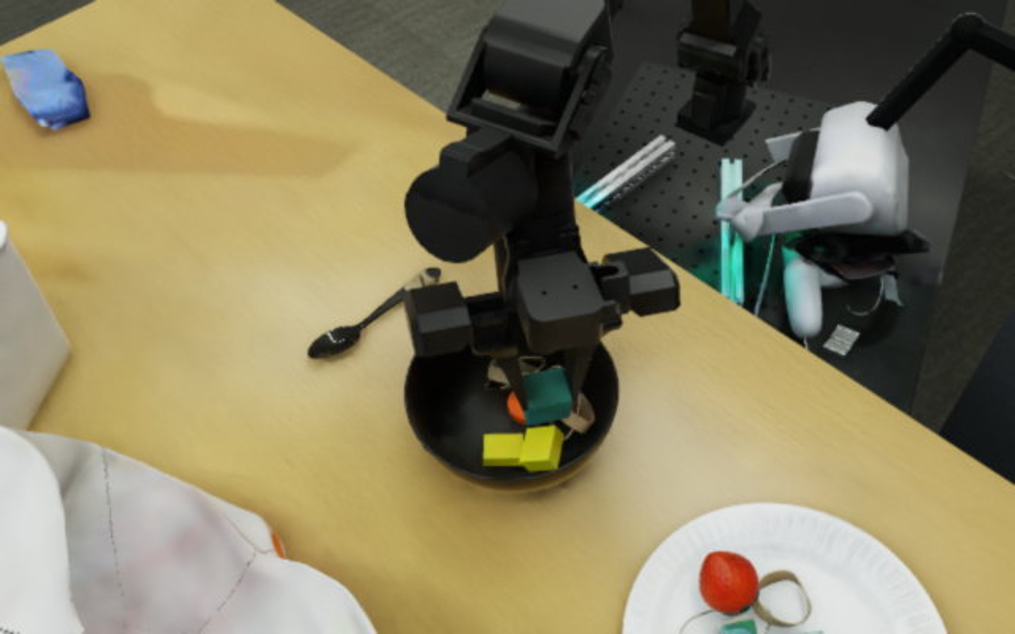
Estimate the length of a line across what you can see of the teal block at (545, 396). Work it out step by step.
Real size ≈ 3.8 cm
Edge pixels: (540, 371), (550, 421)
Size in pixels = √((550 − 540)² + (421 − 371)²) = 51 px
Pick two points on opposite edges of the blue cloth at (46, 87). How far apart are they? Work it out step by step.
Real size ≈ 7.5 cm
Edge pixels: (16, 98), (77, 76)
Size in pixels = √((77 − 16)² + (98 − 76)²) = 65 px
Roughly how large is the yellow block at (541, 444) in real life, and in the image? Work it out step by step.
Real size ≈ 3.7 cm
Edge pixels: (537, 470), (545, 426)
Size in pixels = √((545 − 537)² + (470 − 426)²) = 45 px
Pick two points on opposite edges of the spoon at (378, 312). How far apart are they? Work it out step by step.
Real size ≈ 15.2 cm
Edge pixels: (309, 358), (440, 273)
Size in pixels = √((440 − 309)² + (358 − 273)²) = 156 px
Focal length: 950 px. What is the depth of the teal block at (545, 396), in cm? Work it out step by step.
Depth = focal length × real size / size in pixels = 950 × 3.8 / 51 = 70.8 cm
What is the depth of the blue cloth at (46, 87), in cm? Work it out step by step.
Depth = focal length × real size / size in pixels = 950 × 7.5 / 65 = 109.6 cm
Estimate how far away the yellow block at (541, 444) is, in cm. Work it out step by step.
Depth = focal length × real size / size in pixels = 950 × 3.7 / 45 = 78.1 cm
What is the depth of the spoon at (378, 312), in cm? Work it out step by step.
Depth = focal length × real size / size in pixels = 950 × 15.2 / 156 = 92.6 cm
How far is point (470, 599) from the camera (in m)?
0.722
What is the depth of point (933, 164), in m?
1.212
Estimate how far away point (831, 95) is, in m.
1.305
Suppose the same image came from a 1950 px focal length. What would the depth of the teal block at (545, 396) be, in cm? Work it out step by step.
Depth = focal length × real size / size in pixels = 1950 × 3.8 / 51 = 145.3 cm
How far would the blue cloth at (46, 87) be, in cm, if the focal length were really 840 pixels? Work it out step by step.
Depth = focal length × real size / size in pixels = 840 × 7.5 / 65 = 96.9 cm
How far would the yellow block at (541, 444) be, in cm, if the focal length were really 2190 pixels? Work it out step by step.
Depth = focal length × real size / size in pixels = 2190 × 3.7 / 45 = 180.1 cm
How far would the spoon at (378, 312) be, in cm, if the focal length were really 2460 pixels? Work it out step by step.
Depth = focal length × real size / size in pixels = 2460 × 15.2 / 156 = 239.7 cm
